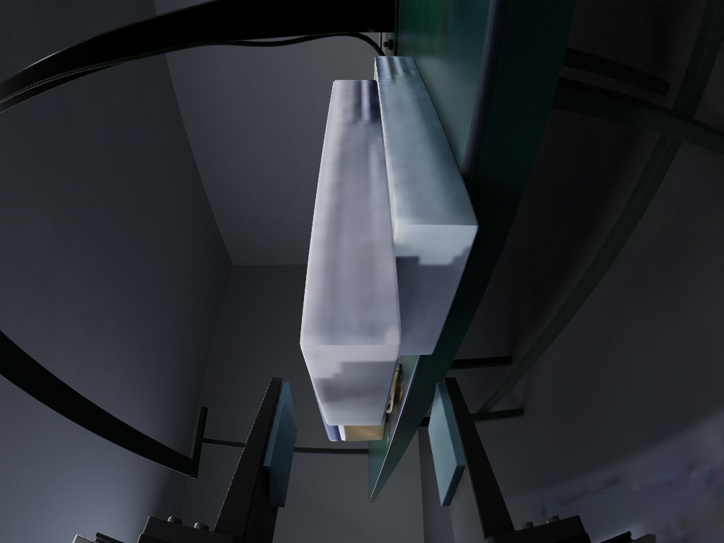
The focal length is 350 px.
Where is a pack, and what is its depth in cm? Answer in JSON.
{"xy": [350, 337], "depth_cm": 10.2}
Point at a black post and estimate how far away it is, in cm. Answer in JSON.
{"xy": [75, 60], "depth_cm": 32.0}
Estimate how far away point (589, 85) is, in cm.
38.2
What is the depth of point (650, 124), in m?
0.387
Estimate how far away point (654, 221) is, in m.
0.707
